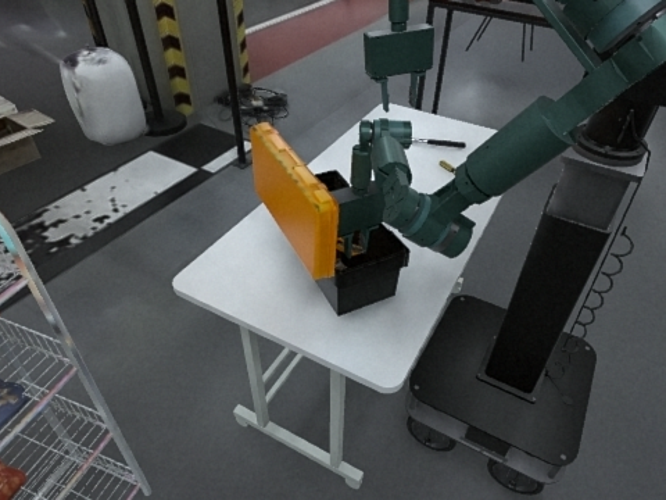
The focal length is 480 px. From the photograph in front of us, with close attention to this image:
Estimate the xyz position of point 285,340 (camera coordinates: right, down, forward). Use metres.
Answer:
(-0.100, 0.192, 1.024)

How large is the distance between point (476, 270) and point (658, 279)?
2.857 feet

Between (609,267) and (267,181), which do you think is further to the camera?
(609,267)

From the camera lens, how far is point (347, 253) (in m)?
1.101

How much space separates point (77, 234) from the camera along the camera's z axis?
245.9 centimetres

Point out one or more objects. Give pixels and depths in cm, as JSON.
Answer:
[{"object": "toolbox", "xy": [289, 182], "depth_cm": 93.2}]

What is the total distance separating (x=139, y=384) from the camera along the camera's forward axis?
180.8 centimetres

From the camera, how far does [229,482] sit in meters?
1.538

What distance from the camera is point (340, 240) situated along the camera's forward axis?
1.183 metres

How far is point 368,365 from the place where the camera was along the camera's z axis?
3.202 ft

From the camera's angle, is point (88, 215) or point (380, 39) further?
point (88, 215)

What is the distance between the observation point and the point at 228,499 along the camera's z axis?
1.500 metres

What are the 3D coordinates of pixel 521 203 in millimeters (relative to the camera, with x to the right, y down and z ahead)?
(1073, -265, 2708)

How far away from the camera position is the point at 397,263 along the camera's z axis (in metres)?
1.024

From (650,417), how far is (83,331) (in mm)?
2196

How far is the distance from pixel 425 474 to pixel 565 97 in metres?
1.383

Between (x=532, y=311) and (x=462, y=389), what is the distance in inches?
13.34

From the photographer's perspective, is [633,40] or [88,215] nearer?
[633,40]
